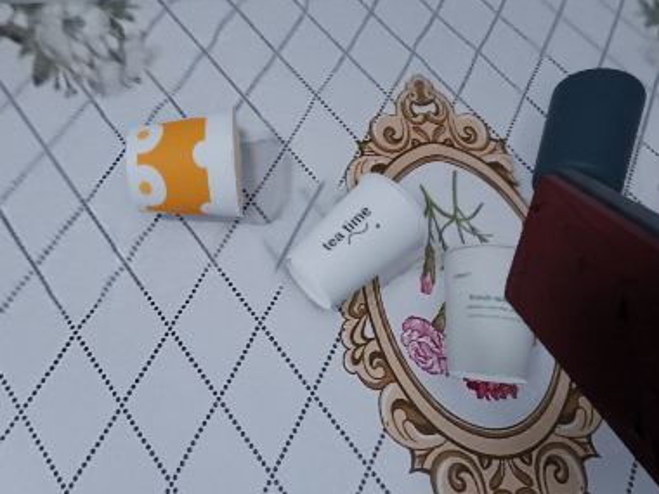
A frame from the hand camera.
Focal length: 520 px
lateral correction for the white paper cup at x=375, y=238 ... Right
the spot at pixel x=590, y=141 ahead of fingertips along the gripper's axis ... 32.0 centimetres
the white paper cup at x=375, y=238 forward distance from tips along the gripper's pointing direction ... 25.3 centimetres
the spot at pixel x=597, y=160 lateral offset from jaws ... Right: 26.5 centimetres
tool tip to the spot at pixel x=221, y=125 along axis ... 29.5 centimetres
wrist image vertical delta from the gripper axis to the white paper cup at x=375, y=238 ... Down: 12.3 centimetres
the spot at pixel x=221, y=125 lateral side relative to the gripper ... Left
